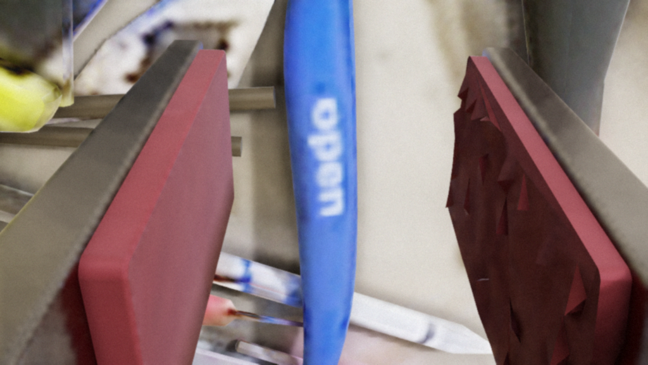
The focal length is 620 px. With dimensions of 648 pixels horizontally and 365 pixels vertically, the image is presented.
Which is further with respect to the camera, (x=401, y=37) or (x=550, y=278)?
(x=401, y=37)

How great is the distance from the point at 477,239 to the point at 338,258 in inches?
2.51

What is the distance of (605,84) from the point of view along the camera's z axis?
12.1cm

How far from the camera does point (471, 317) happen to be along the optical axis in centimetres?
15.1

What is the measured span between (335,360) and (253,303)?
2.4 cm

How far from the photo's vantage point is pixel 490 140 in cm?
6.2

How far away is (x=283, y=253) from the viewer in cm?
14.1

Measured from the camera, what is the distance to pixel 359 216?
13.6cm

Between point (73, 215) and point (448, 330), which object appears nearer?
point (73, 215)

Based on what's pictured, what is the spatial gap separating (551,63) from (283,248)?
69 millimetres

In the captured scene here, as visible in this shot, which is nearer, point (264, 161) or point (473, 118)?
point (473, 118)

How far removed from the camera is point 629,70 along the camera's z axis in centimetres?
11.9

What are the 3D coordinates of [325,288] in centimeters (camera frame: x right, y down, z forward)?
(0.0, 2.2, 13.0)

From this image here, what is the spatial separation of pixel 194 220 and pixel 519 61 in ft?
0.132

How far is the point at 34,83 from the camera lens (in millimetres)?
95

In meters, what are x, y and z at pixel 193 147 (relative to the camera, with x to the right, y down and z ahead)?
(-0.012, -0.003, 0.057)

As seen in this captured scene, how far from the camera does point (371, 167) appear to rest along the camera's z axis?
13.0cm
